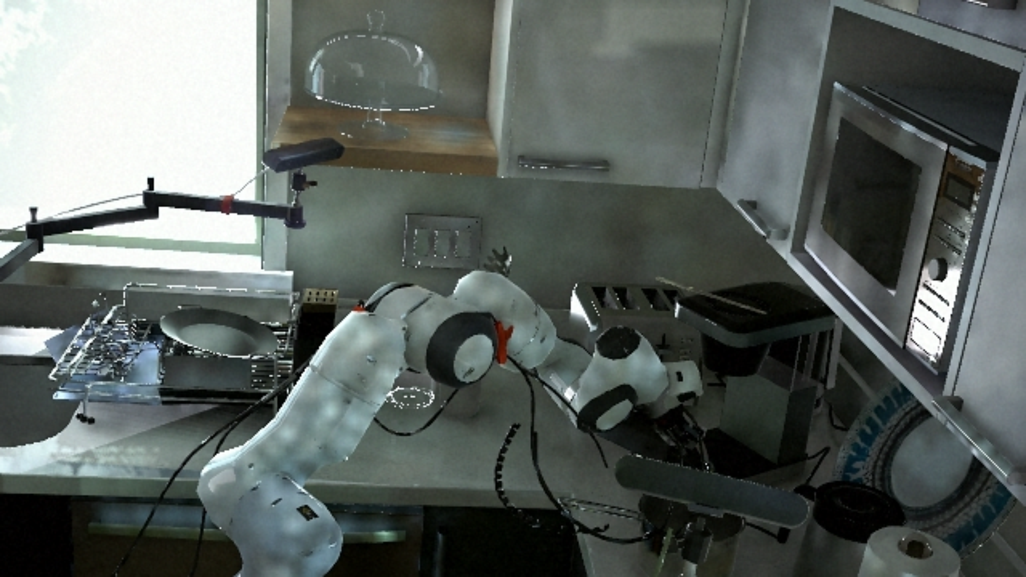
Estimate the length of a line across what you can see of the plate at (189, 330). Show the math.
Real size ≈ 23.0 cm
Edge pixels: (158, 324), (278, 341)
Size in the image = √((278 − 158)² + (341 − 324)²) = 121 px
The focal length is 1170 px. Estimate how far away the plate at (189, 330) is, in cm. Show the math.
Distance from the camera = focal length × real size / size in the image = 1170 × 23.0 / 121 = 222.4 cm
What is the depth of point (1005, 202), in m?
1.224
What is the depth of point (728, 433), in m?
2.294
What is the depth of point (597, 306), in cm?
244.8
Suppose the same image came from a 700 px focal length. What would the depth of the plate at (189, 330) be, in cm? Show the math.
Distance from the camera = focal length × real size / size in the image = 700 × 23.0 / 121 = 133.1 cm
